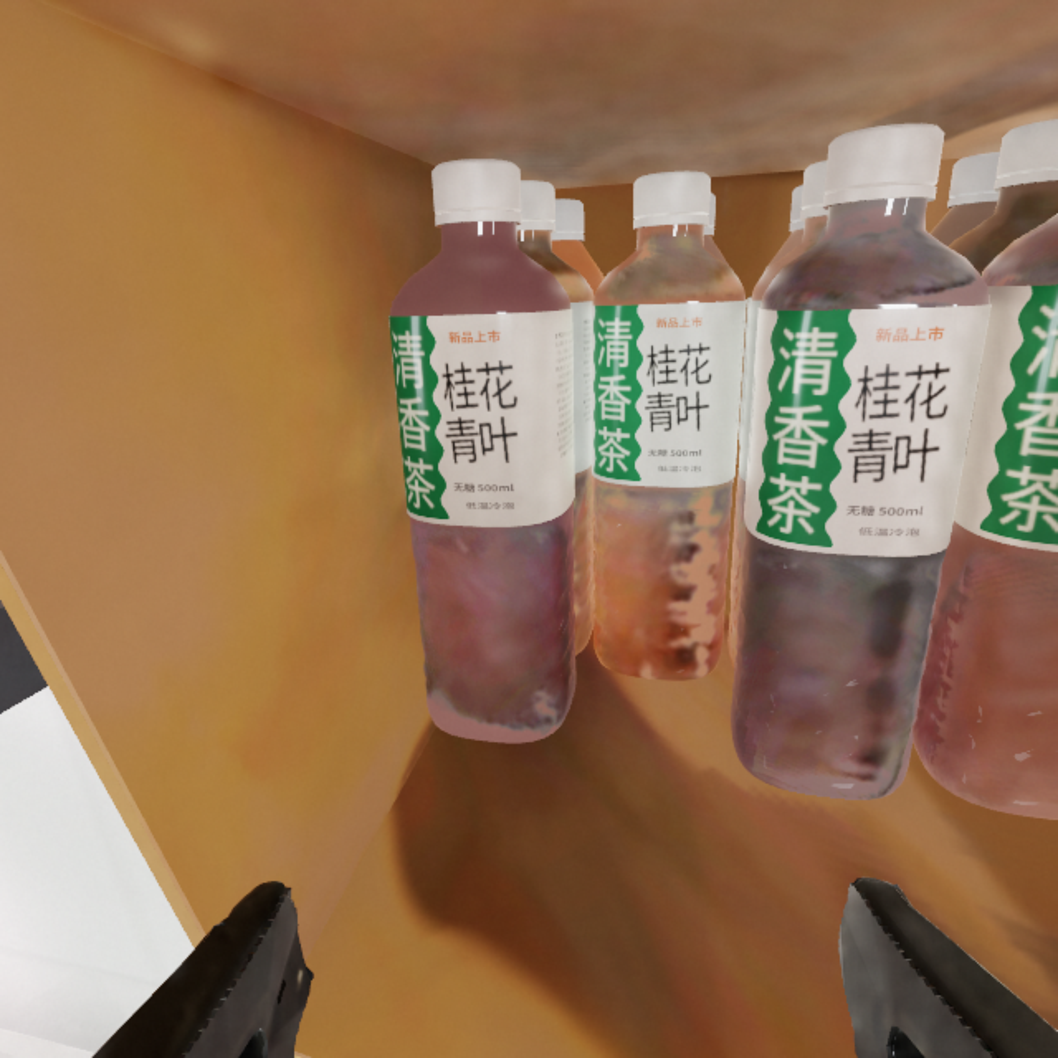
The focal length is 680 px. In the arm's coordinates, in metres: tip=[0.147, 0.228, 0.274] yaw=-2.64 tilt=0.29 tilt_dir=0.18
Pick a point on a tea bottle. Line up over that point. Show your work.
Tea bottle: at (516, 541)
Spot straight below the gripper: (685, 487)
Offset right in the picture ≈ -0.051 m
Offset up in the picture ≈ -0.006 m
Picture right, in the arm's axes = (cos(yaw), sin(yaw)) = (cos(-2.64), sin(-2.64)) = (-0.877, -0.481)
Picture up, in the arm's axes = (-sin(yaw), cos(yaw)) = (0.481, -0.877)
Move = offset right × picture right + offset up × picture up = -0.051 × (-0.877, -0.481) + (-0.006) × (0.481, -0.877) = (0.042, 0.030) m
New position = tip + move = (0.147, 0.228) + (0.042, 0.030) = (0.189, 0.258) m
Distance to move = √(0.042² + 0.030²) = 0.052 m
Lined up before the move (within 0.02 m)? 0.052 ≥ 0.02, so no
